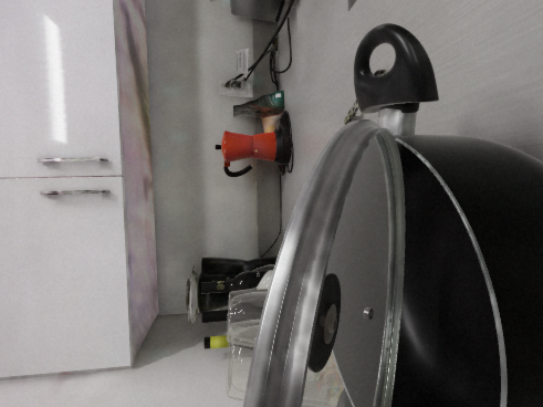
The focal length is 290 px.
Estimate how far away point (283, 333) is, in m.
0.074
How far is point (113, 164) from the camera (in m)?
0.758
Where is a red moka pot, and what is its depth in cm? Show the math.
Pixel: (246, 146)
Endpoints: (222, 153), (276, 153)
Span in pixels = 276 - 222 = 54 px
Real span: about 17.6 cm
Depth = focal length * real span / span in pixels = 290 * 17.6 / 54 = 94.5 cm
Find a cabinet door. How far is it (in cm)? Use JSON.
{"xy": [38, 53], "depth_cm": 72.7}
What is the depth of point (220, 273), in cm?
100.7
